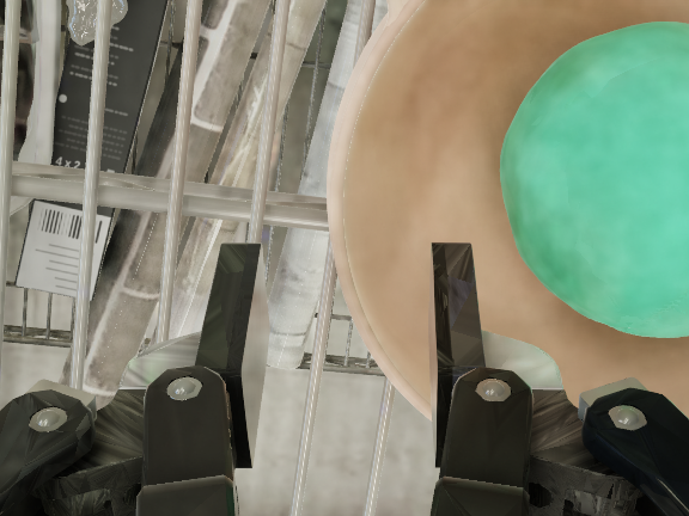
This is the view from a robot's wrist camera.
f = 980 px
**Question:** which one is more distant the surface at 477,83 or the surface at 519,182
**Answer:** surface at 477,83

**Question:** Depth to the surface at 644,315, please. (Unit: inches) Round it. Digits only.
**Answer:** 8

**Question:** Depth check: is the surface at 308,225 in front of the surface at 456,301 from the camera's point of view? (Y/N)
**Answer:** N

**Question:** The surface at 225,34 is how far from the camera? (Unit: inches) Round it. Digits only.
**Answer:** 29

